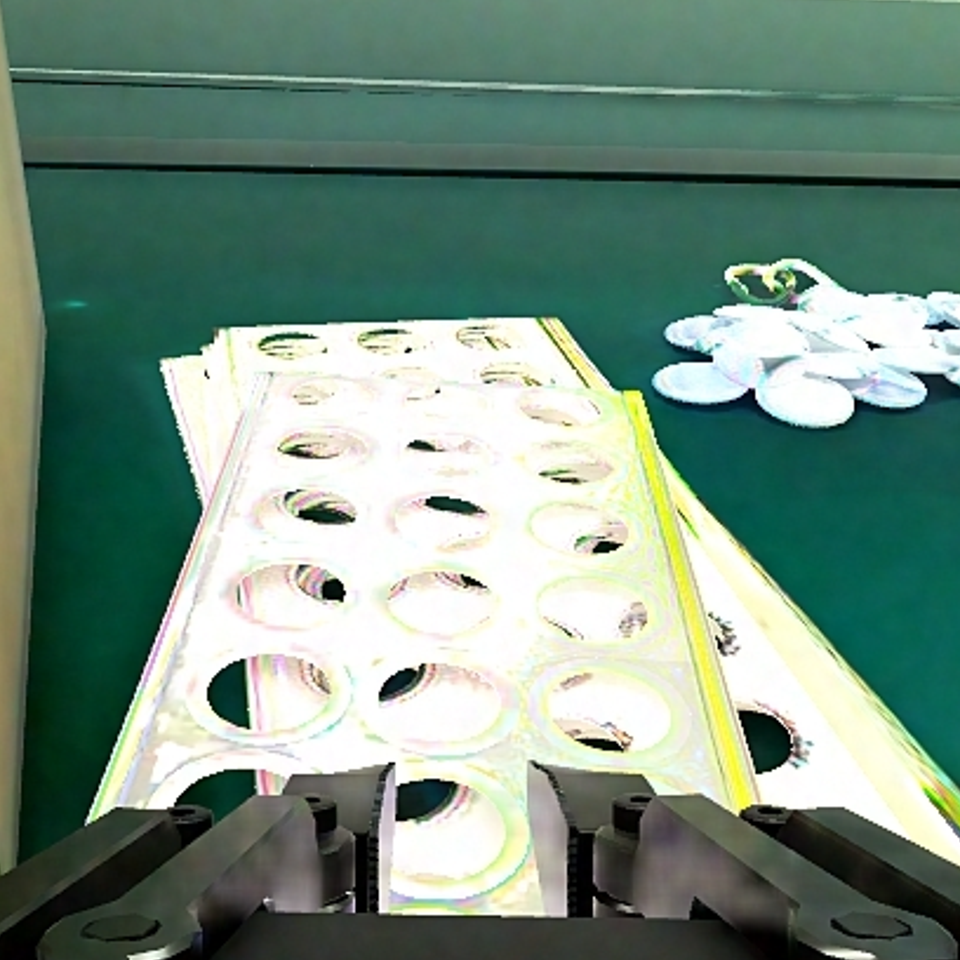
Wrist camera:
1. Please find the distance between the surface at [685, 565] and the gripper's fingertips.
About 11.3 cm from the surface at [685, 565].
2. my fingertips and the white holed sheet @ [151, 754], less than 10 cm apart?
yep
3. Lateral shift needed to align the end effector with the surface at [709, 768]?
4.8 cm to the right.
4. teleop check: sideways distance from claw to the surface at [448, 829]?
Probably 0.2 cm to the left.
